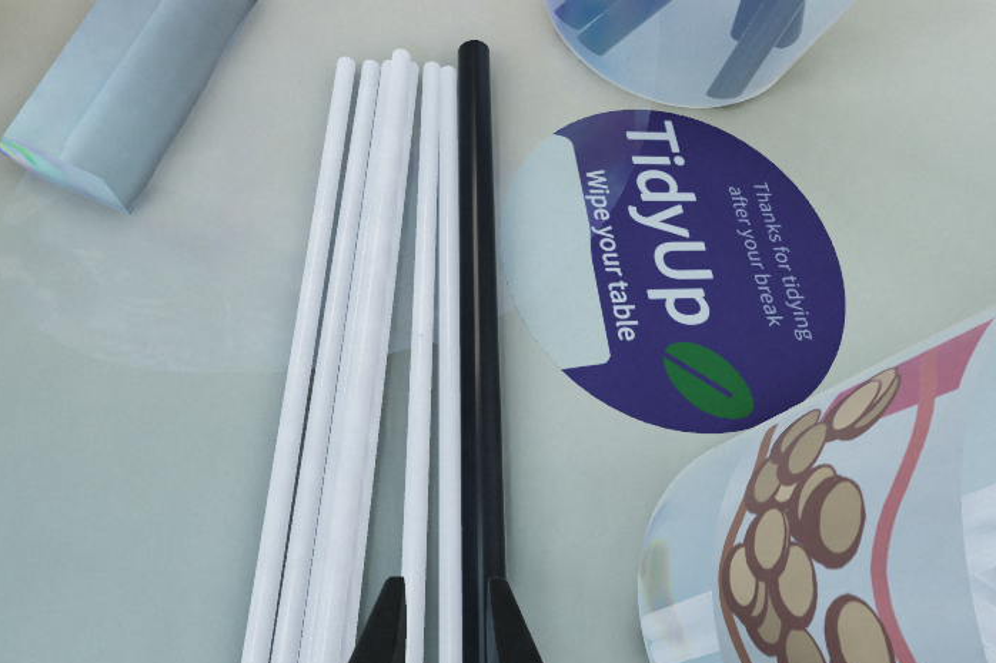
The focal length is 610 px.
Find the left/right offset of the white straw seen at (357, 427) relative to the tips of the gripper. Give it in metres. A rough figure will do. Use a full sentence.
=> In the left-right direction, the white straw seen at (357, 427) is displaced from the claw by 0.02 m left.
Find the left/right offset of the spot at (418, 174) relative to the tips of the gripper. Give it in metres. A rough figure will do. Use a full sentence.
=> In the left-right direction, the spot at (418, 174) is displaced from the claw by 0.01 m left.
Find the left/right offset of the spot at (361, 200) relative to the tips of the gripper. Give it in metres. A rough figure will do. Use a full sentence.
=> In the left-right direction, the spot at (361, 200) is displaced from the claw by 0.03 m left.
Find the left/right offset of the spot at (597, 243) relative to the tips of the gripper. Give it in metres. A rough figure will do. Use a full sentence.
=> In the left-right direction, the spot at (597, 243) is displaced from the claw by 0.05 m right.
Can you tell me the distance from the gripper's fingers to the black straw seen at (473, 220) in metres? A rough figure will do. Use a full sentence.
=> Measured from the fingertips, the black straw seen at (473, 220) is 0.11 m away.
